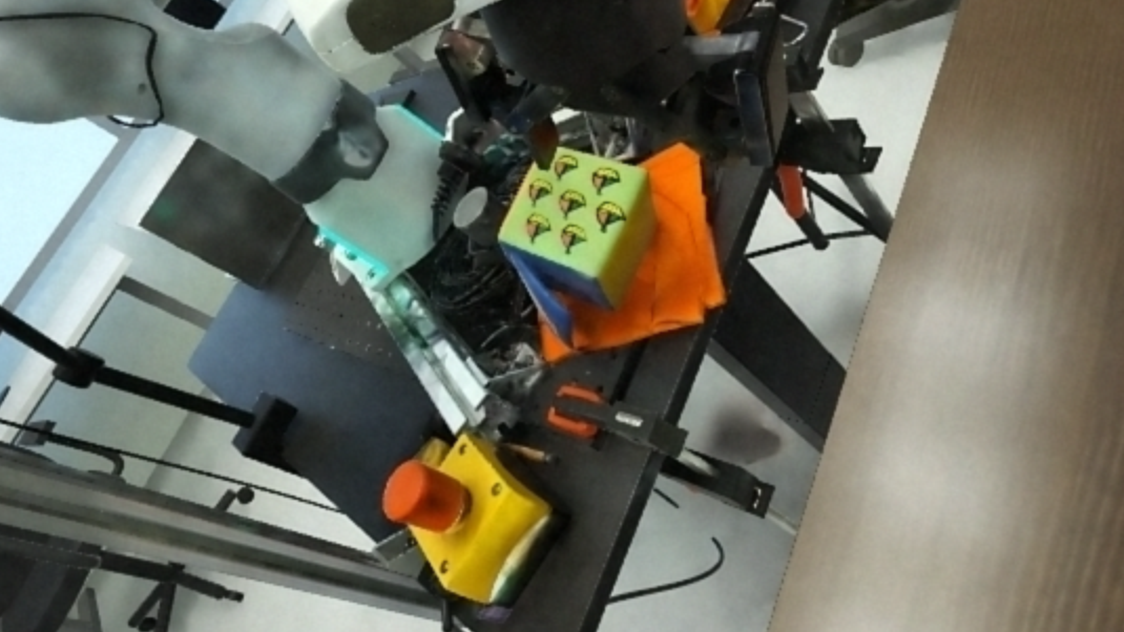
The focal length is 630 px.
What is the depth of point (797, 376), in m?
0.628
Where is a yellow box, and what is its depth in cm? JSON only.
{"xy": [490, 504], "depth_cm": 38.4}
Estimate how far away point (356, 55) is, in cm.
18.0
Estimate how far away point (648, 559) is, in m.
1.119
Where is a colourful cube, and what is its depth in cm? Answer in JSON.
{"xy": [562, 215], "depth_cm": 39.5}
